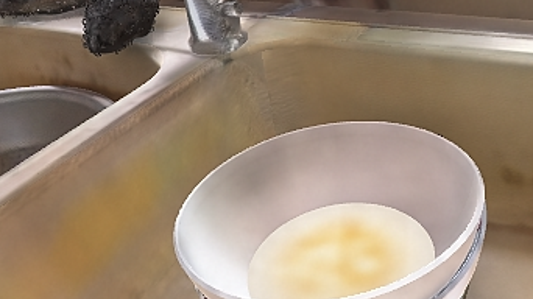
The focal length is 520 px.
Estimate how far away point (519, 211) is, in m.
0.401
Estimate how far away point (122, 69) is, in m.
0.482
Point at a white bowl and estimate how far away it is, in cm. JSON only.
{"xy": [257, 243], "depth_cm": 32.0}
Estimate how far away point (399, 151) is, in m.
0.337
